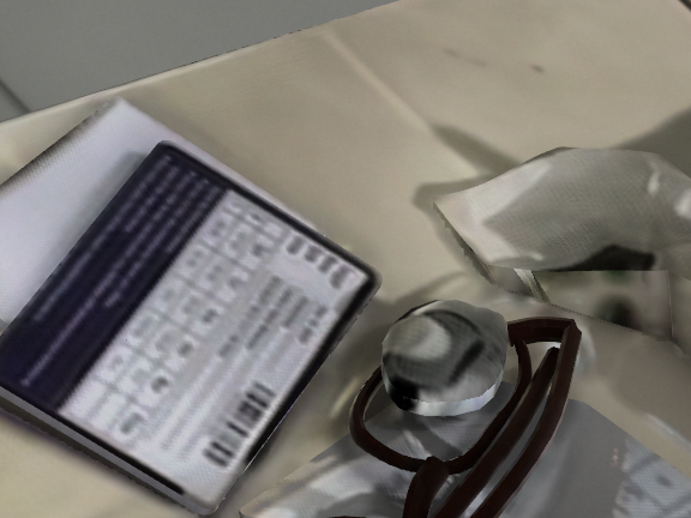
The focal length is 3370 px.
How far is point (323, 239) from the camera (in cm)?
69.1
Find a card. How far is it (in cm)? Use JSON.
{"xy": [137, 366], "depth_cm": 64.6}
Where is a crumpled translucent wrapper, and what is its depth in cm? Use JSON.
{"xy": [650, 278], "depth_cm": 70.3}
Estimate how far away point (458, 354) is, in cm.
65.8
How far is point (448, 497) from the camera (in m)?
0.622
